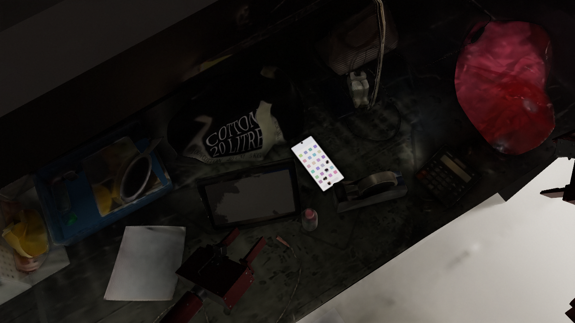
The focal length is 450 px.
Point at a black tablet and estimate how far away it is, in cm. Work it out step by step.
Position in the image: (225, 202)
Opposite edges: (204, 207), (298, 185)
Apparent span = √((298 − 204)² + (207 − 185)²) = 97 px
Real span ≈ 24.9 cm
Distance = focal length × real span ÷ apparent span = 450 × 24.9 ÷ 97 = 115.5 cm
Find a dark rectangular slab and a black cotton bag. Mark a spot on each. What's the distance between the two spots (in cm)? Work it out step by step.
Dark rectangular slab: at (338, 99), depth ≈ 132.1 cm
Black cotton bag: at (235, 119), depth ≈ 119.4 cm
Gap in the image plane ≈ 30.0 cm
Depth gap = 132.1 − 119.4 = 12.7 cm
Straight-line distance = √(gap in the image plane² + depth gap²) = √(30.0² + 12.7²) = 32.6 cm
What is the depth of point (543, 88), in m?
1.223
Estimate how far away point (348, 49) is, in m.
1.340
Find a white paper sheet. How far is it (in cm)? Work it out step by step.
Position in the image: (160, 256)
Opposite edges: (139, 300), (150, 225)
Apparent span = √((150 − 139)² + (300 − 225)²) = 76 px
Real span ≈ 19.6 cm
Distance = focal length × real span ÷ apparent span = 450 × 19.6 ÷ 76 = 116.1 cm
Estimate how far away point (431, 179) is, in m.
1.208
